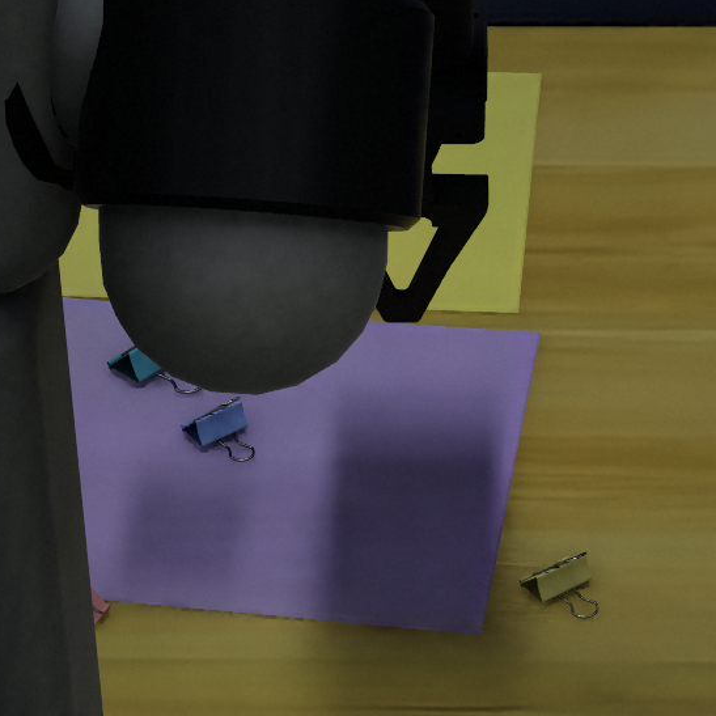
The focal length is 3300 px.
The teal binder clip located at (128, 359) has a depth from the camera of 152 centimeters.
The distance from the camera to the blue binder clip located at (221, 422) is 147 centimeters.
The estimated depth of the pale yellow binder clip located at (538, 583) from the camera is 137 centimeters.
